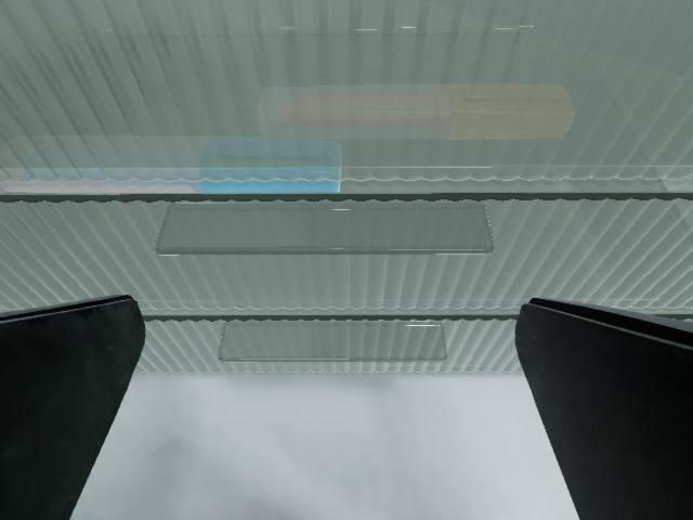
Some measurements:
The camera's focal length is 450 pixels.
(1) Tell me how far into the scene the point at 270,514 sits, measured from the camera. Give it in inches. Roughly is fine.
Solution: About 6 inches from the camera.
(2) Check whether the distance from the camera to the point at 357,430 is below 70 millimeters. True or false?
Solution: False
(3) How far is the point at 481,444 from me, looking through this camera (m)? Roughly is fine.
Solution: About 0.16 meters.
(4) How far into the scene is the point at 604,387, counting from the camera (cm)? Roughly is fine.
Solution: It's roughly 7 centimeters from the lens.
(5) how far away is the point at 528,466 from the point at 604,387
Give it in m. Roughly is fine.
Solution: It comes to 0.11 meters.
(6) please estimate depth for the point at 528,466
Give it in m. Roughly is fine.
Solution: Maybe 0.16 meters.
